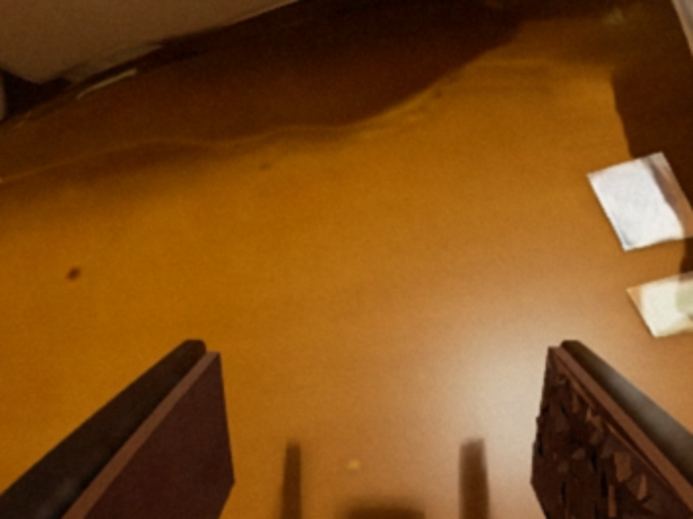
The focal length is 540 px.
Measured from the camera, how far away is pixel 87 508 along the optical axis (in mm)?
39

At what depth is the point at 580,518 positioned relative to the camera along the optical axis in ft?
0.191

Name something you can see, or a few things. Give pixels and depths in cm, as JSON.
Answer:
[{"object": "pale green packet", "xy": [676, 297], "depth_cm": 16.9}, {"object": "desiccant packet", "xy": [650, 201], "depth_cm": 18.4}]

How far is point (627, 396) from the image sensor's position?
0.057 m

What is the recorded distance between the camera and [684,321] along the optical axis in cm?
16.6

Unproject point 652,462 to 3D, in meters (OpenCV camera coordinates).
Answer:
(0.029, 0.019, 0.043)

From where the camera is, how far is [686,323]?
16.5 centimetres

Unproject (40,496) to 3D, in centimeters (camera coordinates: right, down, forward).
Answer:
(-2.7, 1.9, 3.8)

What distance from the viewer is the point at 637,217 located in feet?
0.602

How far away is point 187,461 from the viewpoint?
0.064m

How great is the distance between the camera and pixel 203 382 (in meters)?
0.073
